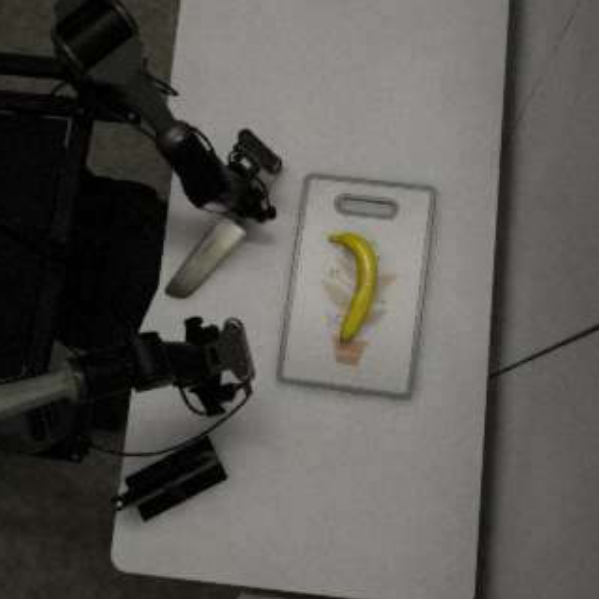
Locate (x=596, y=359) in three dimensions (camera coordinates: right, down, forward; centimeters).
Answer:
(29.6, 6.0, 77.5)

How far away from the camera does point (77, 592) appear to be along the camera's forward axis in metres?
1.996

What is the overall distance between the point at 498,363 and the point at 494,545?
301 mm

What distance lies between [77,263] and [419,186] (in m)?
0.919

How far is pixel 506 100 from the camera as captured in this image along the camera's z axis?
4.907 ft

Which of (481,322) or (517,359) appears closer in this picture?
(517,359)

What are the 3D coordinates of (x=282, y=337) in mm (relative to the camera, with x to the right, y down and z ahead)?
(-29, 64, 1311)

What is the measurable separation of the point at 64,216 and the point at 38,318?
190mm

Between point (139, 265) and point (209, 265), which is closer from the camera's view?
point (209, 265)

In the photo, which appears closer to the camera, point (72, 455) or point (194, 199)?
point (194, 199)

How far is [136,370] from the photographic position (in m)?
0.941

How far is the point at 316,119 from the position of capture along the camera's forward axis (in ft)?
4.551

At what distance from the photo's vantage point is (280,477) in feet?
4.201

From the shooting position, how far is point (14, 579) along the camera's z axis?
6.607 ft

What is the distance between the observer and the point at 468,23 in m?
1.398

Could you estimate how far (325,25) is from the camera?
1.418m

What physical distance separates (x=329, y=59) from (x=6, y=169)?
24.52 inches
